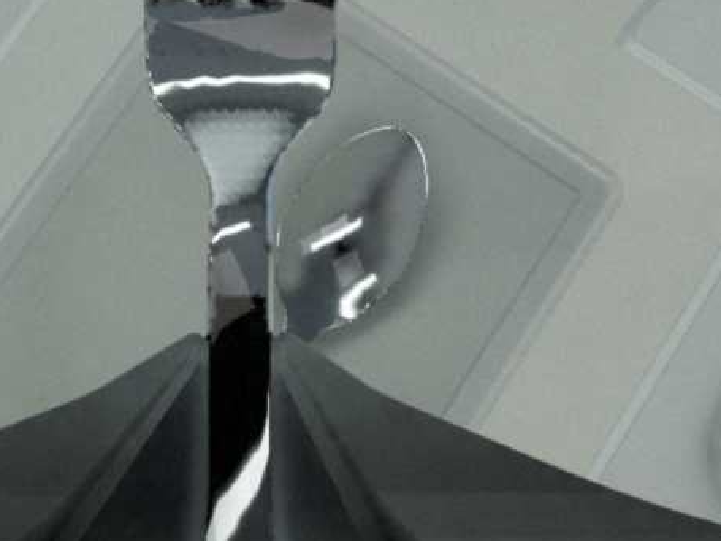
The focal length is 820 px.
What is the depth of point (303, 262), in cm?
24.5
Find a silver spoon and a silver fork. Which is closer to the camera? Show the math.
Silver spoon: pixel (347, 227), depth ≈ 24.6 cm
Silver fork: pixel (270, 80), depth ≈ 10.5 cm
Comparison: 10.5 < 24.6
Answer: silver fork
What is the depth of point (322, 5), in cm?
10.5
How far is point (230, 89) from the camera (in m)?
0.10
